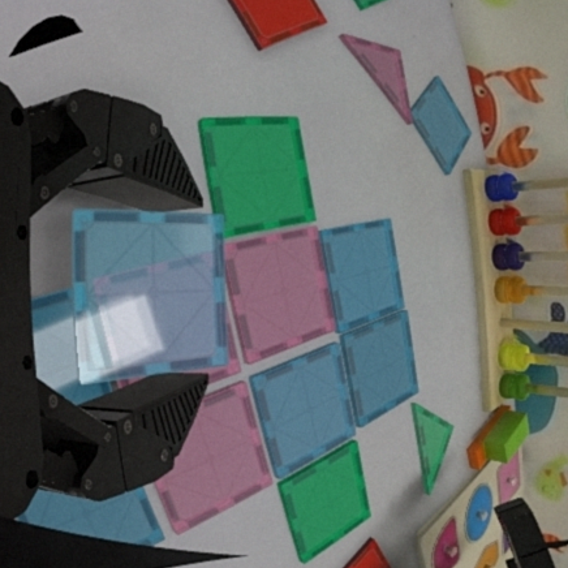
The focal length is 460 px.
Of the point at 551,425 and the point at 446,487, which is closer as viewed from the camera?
the point at 446,487

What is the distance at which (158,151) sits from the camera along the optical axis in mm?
161

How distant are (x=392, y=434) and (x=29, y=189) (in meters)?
0.35

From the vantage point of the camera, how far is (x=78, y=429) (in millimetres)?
110

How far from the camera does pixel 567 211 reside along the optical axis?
1.318 ft

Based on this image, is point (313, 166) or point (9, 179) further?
point (313, 166)

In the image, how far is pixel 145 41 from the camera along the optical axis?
9.53 inches

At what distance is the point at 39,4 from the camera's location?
7.97 inches

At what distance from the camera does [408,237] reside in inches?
14.83

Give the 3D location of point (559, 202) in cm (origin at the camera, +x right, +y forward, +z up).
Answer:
(28.2, 40.7, 9.1)

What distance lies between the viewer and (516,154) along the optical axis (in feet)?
1.43

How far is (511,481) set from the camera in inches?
18.53

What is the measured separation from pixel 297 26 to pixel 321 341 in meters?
0.23

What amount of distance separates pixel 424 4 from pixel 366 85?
16.3 centimetres

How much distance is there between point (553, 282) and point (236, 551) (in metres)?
0.41

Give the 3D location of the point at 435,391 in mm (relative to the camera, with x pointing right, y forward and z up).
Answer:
(140, 398, -100)

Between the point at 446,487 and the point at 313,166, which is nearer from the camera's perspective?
the point at 313,166
